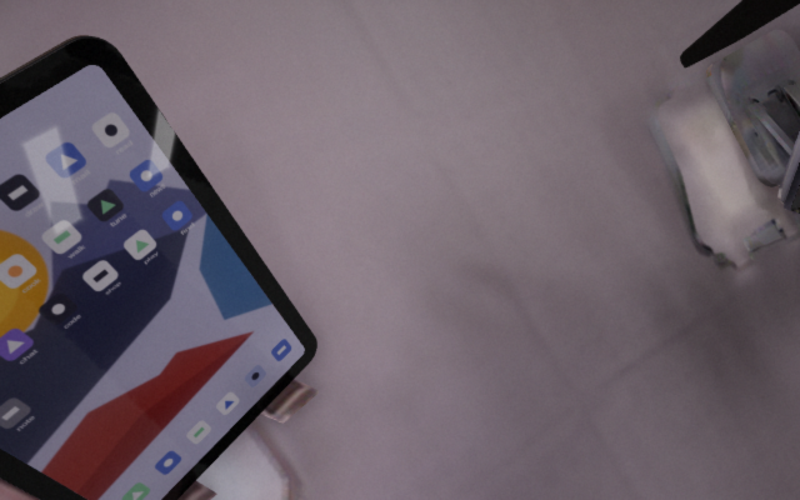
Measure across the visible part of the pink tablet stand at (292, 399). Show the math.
Actual size ≈ 2.5 cm
Edge pixels: (273, 418), (307, 385)
Size in pixels = √((307 − 273)² + (418 − 385)²) = 47 px
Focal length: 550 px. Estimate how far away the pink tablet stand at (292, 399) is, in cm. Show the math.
Depth = focal length × actual size / size in pixels = 550 × 2.5 / 47 = 29.3 cm
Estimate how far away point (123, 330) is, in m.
0.239
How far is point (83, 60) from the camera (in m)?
0.198
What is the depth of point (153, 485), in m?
0.275
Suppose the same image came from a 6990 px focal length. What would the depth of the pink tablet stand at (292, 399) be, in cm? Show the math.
Depth = focal length × actual size / size in pixels = 6990 × 2.5 / 47 = 371.8 cm
